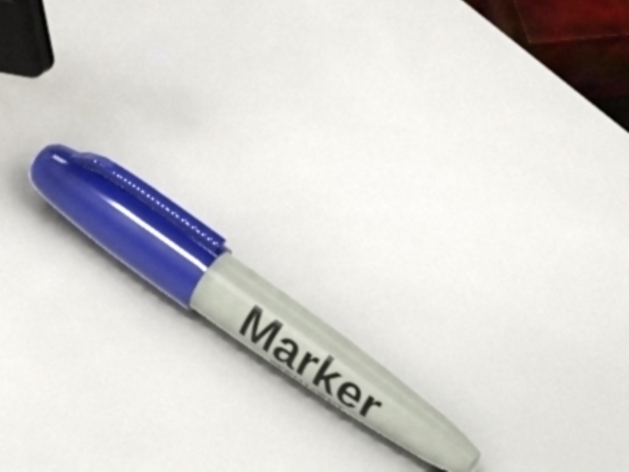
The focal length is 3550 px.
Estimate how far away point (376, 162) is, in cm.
93.1
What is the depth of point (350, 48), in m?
0.961
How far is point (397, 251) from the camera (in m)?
0.908
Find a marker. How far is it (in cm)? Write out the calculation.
Position in the image: (346, 376)
Endpoints: (322, 397), (358, 347)
Size in the image = √((358 - 322)² + (397 - 347)²) = 62 px
Actual size ≈ 1.5 cm
Distance = focal length · actual size / size in the image = 3550 · 1.5 / 62 = 85.9 cm
